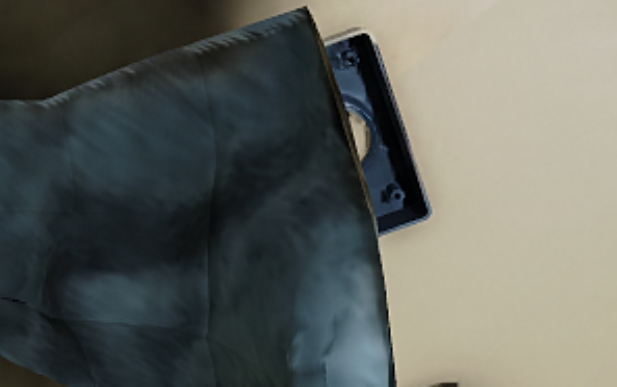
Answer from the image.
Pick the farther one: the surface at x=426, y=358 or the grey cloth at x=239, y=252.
the surface at x=426, y=358
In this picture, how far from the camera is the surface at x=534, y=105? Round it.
roughly 32 cm
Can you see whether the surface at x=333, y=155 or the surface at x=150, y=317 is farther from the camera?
the surface at x=150, y=317
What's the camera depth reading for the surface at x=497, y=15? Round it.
roughly 31 cm
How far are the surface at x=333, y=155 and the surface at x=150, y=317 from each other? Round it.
roughly 9 cm
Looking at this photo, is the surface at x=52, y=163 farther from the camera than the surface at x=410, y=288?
no
